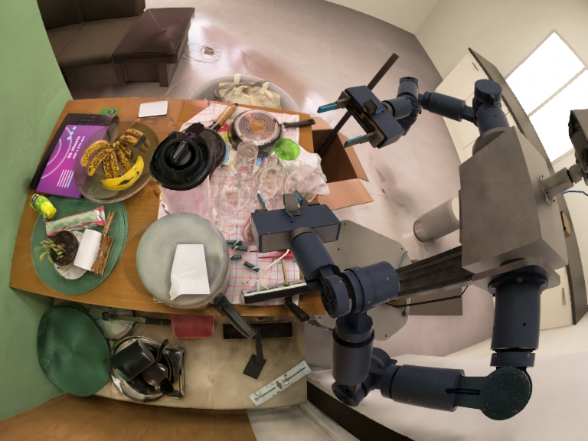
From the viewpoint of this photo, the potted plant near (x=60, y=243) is 21 inches away.
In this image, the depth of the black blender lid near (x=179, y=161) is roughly 20 inches.
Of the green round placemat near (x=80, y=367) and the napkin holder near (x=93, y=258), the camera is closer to the napkin holder.
